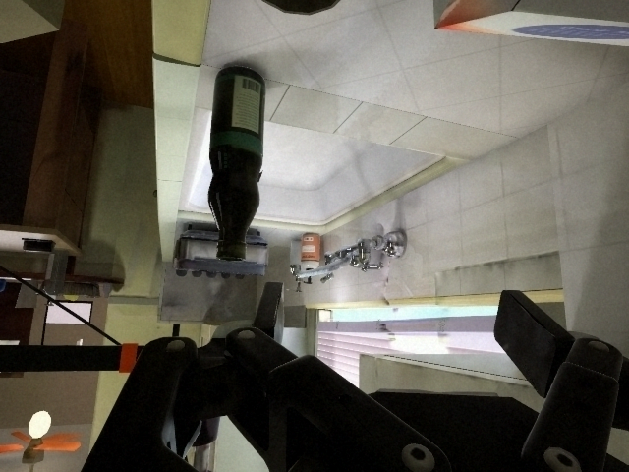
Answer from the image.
Would you say the orange pump bottle near (x=313, y=255) or the chrome faucet spout near (x=334, y=265) is farther from the camera?
=> Probably the orange pump bottle.
Where along the depth axis is the spot at pixel (x=69, y=114), counting from the camera in millimeters?
=> Around 1651 mm.
In this picture, how far from the camera is the dark bottle near (x=239, y=116) in millimeters?
=> About 477 mm from the camera.
What depth would a depth sensor at the camera report for the spot at pixel (x=459, y=278) in millimeters?
=> 774 mm, roughly.
Tell me how far into the scene the spot at pixel (x=428, y=217) sits, measured from the camera. In millimeters, please.
=> It's 884 mm away.
Find the distance between the spot at pixel (x=578, y=405) and the camera. In millimeters, please.
=> Maybe 85 mm.
